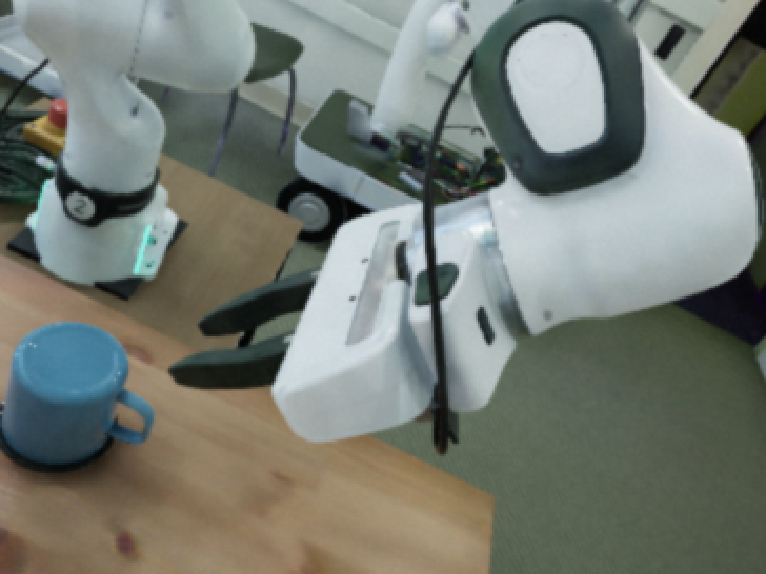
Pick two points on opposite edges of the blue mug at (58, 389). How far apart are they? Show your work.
True span ≈ 11.3 cm
Edge pixels: (33, 331), (91, 464)
Apparent span = sqrt((91 - 33)^2 + (464 - 331)^2) = 145 px
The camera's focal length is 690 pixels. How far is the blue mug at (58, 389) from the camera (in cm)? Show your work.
Depth = focal length * true span / apparent span = 690 * 11.3 / 145 = 53.8 cm
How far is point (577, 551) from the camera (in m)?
1.668
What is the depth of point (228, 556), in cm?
52.8
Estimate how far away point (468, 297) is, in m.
0.347
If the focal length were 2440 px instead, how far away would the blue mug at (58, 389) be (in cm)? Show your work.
Depth = focal length * true span / apparent span = 2440 * 11.3 / 145 = 190.2 cm
